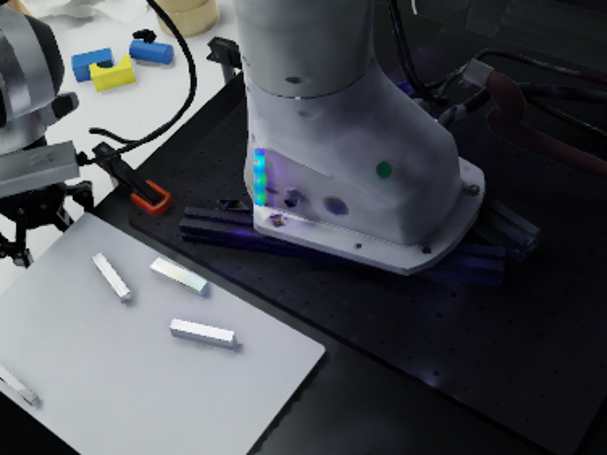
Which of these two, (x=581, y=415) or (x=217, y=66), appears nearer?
(x=581, y=415)

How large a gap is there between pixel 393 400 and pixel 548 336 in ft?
0.455

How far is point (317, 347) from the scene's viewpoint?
2.424 feet

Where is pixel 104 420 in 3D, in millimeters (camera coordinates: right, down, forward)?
(-169, 164, 709)

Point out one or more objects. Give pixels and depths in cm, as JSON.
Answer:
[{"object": "white board", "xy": [181, 439], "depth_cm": 69.3}]

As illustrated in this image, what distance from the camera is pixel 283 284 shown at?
78.1cm

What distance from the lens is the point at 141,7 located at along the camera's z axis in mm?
1315

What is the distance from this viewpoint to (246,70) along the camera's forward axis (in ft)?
2.291

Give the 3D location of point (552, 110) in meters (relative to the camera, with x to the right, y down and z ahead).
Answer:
(0.241, -0.115, 0.867)

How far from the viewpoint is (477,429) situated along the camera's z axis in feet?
2.275

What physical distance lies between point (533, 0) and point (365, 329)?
1.810 metres

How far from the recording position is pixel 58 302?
2.588ft

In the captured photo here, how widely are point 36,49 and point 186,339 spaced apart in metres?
0.297

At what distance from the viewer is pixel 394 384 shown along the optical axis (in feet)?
2.368

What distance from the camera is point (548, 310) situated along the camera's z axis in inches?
29.48

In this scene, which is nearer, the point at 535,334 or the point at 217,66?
the point at 535,334

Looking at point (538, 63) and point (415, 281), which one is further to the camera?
point (538, 63)

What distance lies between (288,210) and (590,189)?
0.284 meters
